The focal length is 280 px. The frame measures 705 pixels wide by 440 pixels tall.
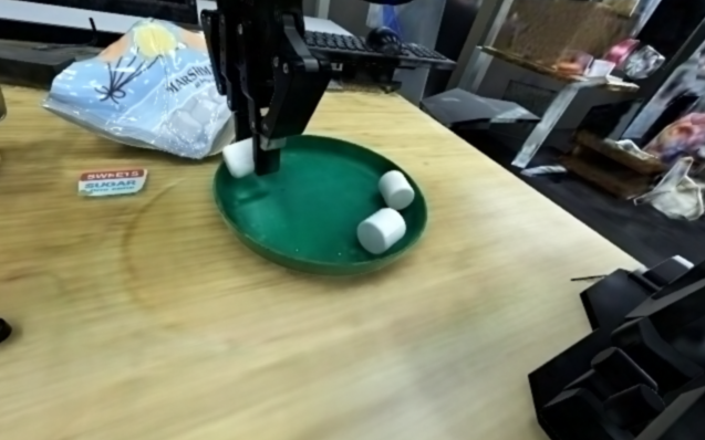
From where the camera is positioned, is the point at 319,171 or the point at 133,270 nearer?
the point at 133,270

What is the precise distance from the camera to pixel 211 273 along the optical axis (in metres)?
0.175

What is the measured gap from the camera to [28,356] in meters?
0.119

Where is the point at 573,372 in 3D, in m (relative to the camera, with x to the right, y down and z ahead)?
(0.132, 0.092, 0.179)

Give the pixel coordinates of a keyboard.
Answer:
(333, 45)

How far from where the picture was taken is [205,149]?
0.257 meters

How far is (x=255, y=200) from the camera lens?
23.3 cm

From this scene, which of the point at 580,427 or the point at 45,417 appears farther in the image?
the point at 580,427

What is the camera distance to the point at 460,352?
17.8cm

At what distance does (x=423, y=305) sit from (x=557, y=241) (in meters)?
0.188

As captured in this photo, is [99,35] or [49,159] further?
[99,35]

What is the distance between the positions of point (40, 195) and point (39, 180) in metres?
0.020

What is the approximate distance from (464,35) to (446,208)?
164.5 cm

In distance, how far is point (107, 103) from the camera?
221 mm

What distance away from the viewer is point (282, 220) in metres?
0.222

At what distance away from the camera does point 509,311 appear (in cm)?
21.2

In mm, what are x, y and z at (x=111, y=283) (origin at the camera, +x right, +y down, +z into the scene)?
(-145, 38, 154)

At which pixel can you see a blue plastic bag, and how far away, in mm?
[178,115], 250 mm

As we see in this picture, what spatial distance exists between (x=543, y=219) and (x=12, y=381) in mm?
424
